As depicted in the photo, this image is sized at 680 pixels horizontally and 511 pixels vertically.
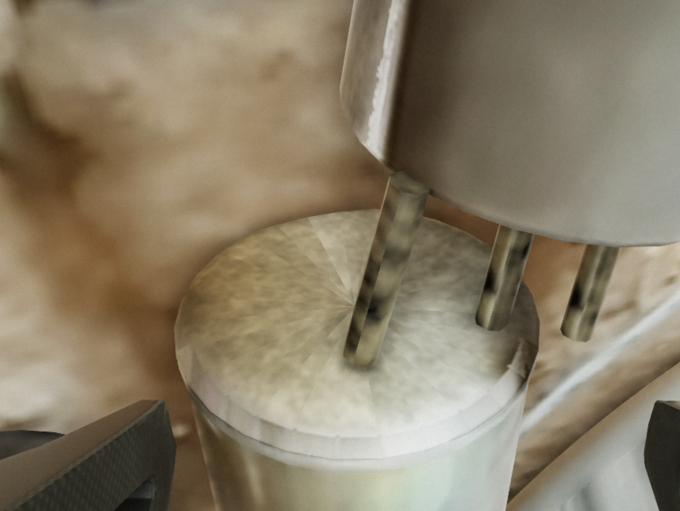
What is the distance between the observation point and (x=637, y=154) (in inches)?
3.24

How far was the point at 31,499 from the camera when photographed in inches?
2.98

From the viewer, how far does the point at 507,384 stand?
0.359 feet

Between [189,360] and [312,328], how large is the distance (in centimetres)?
2.0

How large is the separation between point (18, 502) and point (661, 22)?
0.079 m

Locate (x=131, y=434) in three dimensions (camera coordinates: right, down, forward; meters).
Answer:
(-0.030, 0.025, 0.107)

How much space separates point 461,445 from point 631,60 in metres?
0.056

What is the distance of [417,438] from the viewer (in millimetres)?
102

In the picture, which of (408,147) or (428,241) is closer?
(408,147)

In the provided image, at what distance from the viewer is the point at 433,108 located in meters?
0.088

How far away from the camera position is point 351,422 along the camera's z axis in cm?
10.4

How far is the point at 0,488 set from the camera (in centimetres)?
7.9

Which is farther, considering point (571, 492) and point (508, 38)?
point (571, 492)

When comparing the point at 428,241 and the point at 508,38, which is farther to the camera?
the point at 428,241

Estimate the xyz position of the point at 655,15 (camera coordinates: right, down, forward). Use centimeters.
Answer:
(3.1, -2.3, 7.4)

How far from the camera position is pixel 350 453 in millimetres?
101

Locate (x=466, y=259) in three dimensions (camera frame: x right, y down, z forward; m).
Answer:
(0.022, 0.001, 0.132)

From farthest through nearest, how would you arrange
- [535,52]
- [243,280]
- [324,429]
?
[243,280] → [324,429] → [535,52]

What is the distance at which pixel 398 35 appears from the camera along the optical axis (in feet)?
0.292

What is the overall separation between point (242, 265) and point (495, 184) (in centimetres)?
5.8

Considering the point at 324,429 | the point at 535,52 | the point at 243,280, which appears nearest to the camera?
the point at 535,52
